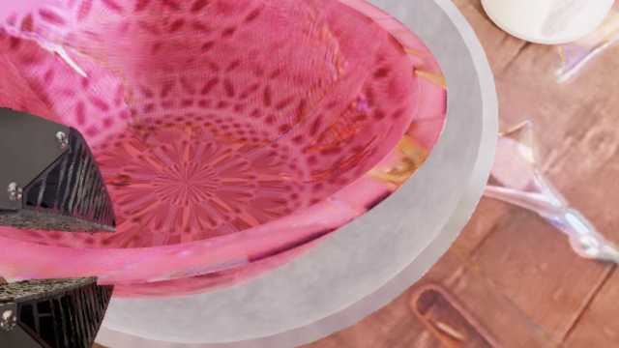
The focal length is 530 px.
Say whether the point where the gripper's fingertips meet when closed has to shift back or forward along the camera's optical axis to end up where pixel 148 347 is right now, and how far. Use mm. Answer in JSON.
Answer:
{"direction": "forward", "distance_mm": 62}

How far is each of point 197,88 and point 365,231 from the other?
0.163 m

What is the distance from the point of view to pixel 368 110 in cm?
31.5

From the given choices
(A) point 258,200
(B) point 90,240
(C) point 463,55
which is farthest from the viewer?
(C) point 463,55

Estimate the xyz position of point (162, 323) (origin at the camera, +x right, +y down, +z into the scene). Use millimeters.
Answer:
(-94, 96, 341)

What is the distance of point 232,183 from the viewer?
1.062ft

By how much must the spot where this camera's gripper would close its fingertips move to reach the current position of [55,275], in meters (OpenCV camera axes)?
(-0.005, 0.004, -0.027)

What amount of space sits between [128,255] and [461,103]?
24.5 cm

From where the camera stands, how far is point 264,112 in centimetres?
36.9

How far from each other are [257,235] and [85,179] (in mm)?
58

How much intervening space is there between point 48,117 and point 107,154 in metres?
0.041

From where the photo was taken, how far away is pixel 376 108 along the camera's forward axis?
0.308 m

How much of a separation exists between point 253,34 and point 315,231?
8.74 inches

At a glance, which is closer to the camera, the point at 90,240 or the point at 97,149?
the point at 90,240

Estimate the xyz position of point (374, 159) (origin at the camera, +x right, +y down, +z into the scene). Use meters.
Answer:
(0.035, -0.008, 0.287)

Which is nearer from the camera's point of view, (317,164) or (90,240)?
(90,240)

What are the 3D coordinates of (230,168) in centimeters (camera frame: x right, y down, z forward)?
(-5.0, -0.3, 33.4)

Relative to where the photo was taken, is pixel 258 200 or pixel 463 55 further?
pixel 463 55

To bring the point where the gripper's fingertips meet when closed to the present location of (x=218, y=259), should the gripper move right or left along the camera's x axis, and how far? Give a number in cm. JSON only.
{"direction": "right", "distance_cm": 4.5}

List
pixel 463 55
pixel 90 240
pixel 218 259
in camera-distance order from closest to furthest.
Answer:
pixel 218 259 → pixel 90 240 → pixel 463 55

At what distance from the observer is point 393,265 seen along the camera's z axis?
334 millimetres

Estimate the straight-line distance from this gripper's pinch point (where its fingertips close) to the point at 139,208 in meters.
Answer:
0.113

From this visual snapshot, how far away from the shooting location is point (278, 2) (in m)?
0.355

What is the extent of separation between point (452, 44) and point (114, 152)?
0.756 ft

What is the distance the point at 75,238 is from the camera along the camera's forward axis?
0.283m

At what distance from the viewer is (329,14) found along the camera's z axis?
33.8 centimetres

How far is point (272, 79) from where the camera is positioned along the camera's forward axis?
37.1cm
